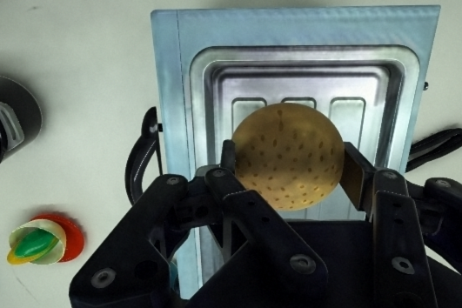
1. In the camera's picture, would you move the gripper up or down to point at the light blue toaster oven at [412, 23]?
up
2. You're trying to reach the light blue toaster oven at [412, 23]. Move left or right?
right
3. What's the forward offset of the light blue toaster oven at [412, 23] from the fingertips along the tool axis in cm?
3.4
